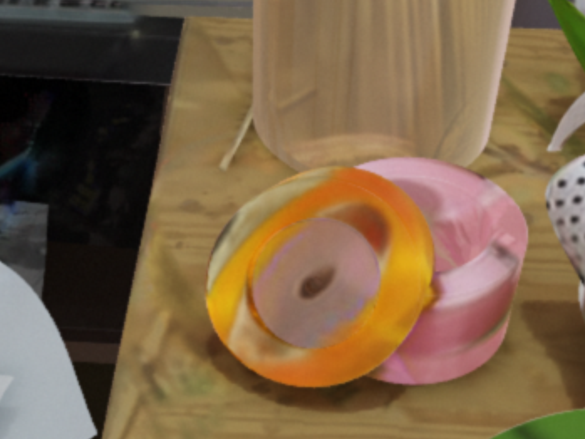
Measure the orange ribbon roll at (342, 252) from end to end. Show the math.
Physical size ≈ 7.2 cm
Edges: (238, 358), (403, 192)
Size in the image = √((403 - 238)² + (358 - 192)²) = 234 px
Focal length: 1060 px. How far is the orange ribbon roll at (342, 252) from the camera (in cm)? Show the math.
Distance = focal length × physical size / size in the image = 1060 × 7.2 / 234 = 32.6 cm
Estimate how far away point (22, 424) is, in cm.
63.2
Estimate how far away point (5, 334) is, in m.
0.654
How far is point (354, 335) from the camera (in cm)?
31.7
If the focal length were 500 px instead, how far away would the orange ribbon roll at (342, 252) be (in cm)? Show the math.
Distance = focal length × physical size / size in the image = 500 × 7.2 / 234 = 15.4 cm
